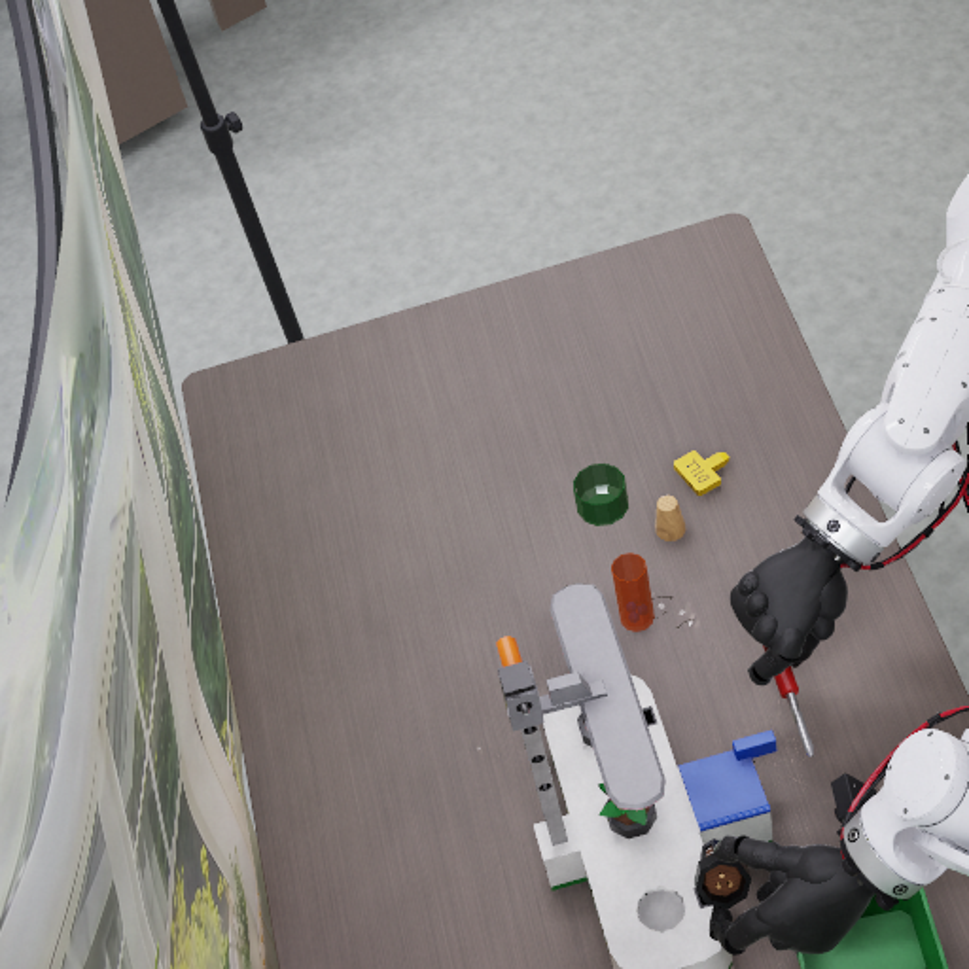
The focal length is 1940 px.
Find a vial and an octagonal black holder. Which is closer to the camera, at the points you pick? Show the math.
Vial: at (629, 574), depth ≈ 202.0 cm
Octagonal black holder: at (746, 877), depth ≈ 169.4 cm
Depths: 169.4 < 202.0
Closer to the camera: octagonal black holder
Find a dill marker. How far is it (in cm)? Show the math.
Pixel: (699, 470)
Opposite edges: (685, 481), (726, 453)
Span in the image = √((726 - 685)² + (481 - 453)²) = 50 px
Actual span ≈ 5.8 cm
Distance from the camera = focal length × actual span / span in the image = 1940 × 5.8 / 50 = 225.0 cm
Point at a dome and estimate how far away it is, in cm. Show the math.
Pixel: (591, 493)
Opposite edges: (600, 464), (600, 525)
Span in the image = 525 - 464 = 61 px
Actual span ≈ 6.9 cm
Distance from the camera = focal length × actual span / span in the image = 1940 × 6.9 / 61 = 219.4 cm
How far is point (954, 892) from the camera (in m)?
1.81
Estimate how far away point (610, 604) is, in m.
2.07
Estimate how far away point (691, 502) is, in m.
2.14
